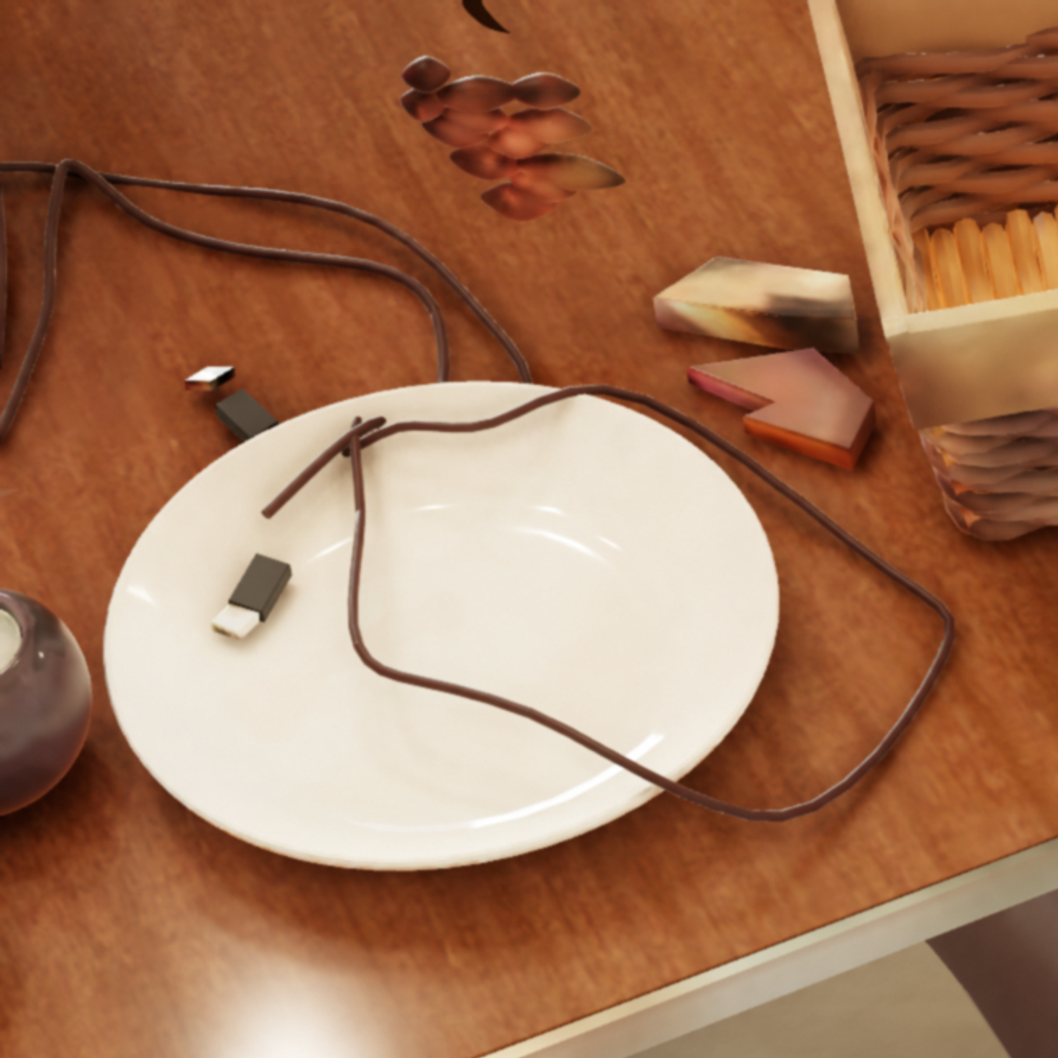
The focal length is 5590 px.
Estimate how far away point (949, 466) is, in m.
1.83
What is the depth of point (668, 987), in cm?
175.1
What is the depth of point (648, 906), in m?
1.77
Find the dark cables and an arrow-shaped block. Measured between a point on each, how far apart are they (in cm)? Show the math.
Dark cables: at (333, 261), depth ≈ 198.8 cm
Arrow-shaped block: at (771, 385), depth ≈ 191.5 cm
Difference in the image plane ≈ 16.2 cm
Depth difference = 198.8 - 191.5 = 7.3 cm
Distance = √(difference in the image plane² + depth difference²) = √(16.2² + 7.3²) = 17.8 cm
